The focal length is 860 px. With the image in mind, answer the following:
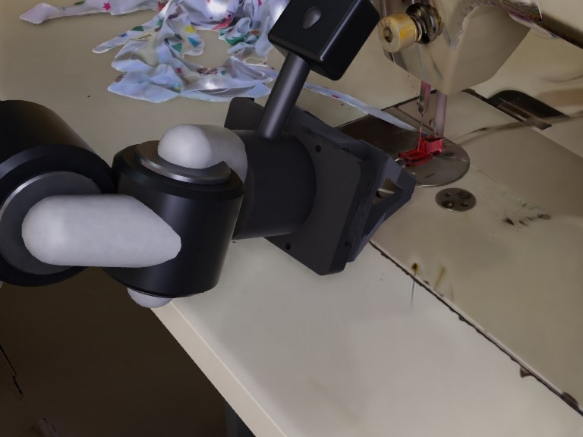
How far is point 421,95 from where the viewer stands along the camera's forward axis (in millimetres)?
558

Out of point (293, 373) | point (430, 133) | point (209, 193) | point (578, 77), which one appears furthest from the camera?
point (578, 77)

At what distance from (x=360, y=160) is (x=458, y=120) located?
0.718 ft

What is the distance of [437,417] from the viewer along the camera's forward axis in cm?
40.9

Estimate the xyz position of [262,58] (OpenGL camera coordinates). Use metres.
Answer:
(-0.024, 0.132, -0.710)

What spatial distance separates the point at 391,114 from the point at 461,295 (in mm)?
199

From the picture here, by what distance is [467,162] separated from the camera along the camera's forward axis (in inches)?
22.95

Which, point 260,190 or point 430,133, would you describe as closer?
point 260,190

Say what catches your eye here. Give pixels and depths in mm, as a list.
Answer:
- printed fabric strip [33, 14]: 775 mm
- white fabric strip [371, 109]: 641 mm

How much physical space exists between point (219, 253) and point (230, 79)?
323mm

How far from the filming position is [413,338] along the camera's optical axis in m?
0.452

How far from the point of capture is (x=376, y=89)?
66.9 cm

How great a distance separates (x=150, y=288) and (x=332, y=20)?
161 millimetres

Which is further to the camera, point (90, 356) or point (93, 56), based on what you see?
point (90, 356)

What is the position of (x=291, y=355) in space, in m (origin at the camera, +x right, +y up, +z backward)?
(0.000, -0.071, -0.443)

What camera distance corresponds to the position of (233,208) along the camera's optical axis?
0.364m

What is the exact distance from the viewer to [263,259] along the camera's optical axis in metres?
0.505

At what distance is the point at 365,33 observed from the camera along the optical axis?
1.410 feet
